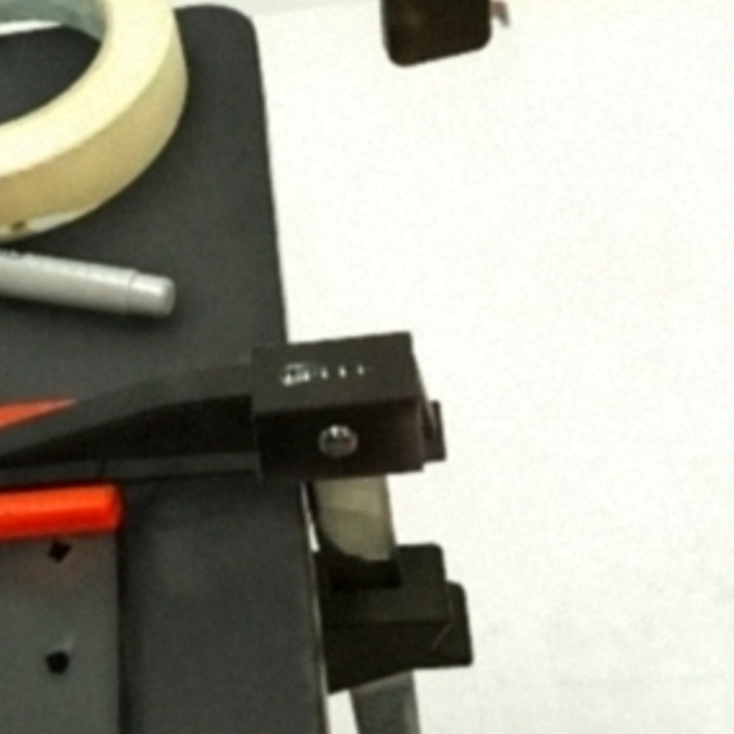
Q: camera to the spot at pixel (60, 494) distance pls
A: Looking through the camera, the spot at pixel (60, 494) is about 11.5in away.
Q: At what distance from the camera does the marker at (55, 286) appear?
A: The picture puts the marker at (55, 286) at a depth of 13.5in.
Q: Which is further into the scene, the spot at pixel (694, 455) or the spot at pixel (265, 601)?
A: Of the spot at pixel (694, 455) and the spot at pixel (265, 601), the more remote from the camera is the spot at pixel (694, 455).
Q: camera to the spot at pixel (637, 250) distance pls
A: Along the camera's viewing axis, the spot at pixel (637, 250) is 51.1in out.
Q: depth from camera for the spot at pixel (70, 145)
A: Along the camera's viewing axis, the spot at pixel (70, 145) is 13.9in out.
Q: does the spot at pixel (180, 363) sit further than 7.3in away from the lens
True or false?
A: True.
Q: Taking depth into account, what's the distance between the spot at pixel (637, 250) and the marker at (55, 286)?
A: The Euclidean distance from the spot at pixel (637, 250) to the marker at (55, 286) measures 39.8in.
Q: The spot at pixel (663, 732) — depth?
A: In this image, the depth of the spot at pixel (663, 732) is roughly 40.8in.
